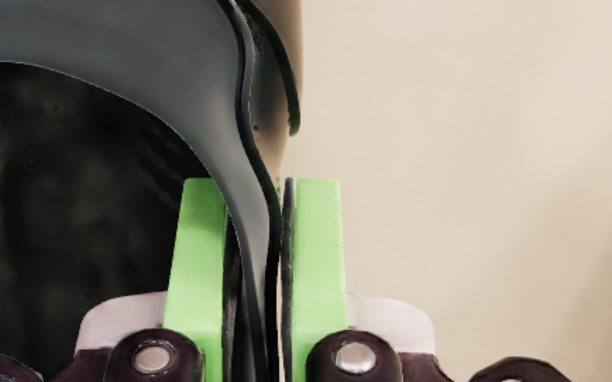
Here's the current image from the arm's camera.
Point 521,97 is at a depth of 25.5 cm.
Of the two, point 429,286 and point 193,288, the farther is point 429,286.
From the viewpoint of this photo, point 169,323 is 13.1 cm away.
